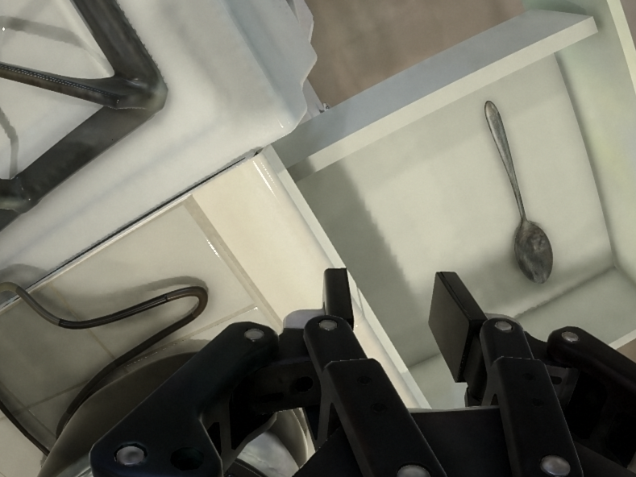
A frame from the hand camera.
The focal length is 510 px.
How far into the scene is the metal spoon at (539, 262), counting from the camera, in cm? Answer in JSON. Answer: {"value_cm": 48.4}
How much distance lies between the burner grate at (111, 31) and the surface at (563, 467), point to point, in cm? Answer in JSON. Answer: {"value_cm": 25.3}
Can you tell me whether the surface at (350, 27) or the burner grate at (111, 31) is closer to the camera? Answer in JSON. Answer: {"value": "burner grate at (111, 31)"}
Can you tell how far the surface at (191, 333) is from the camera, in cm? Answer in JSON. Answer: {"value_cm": 30.7}
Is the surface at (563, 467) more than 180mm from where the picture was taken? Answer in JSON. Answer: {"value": false}
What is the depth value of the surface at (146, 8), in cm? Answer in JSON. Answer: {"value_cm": 22.8}
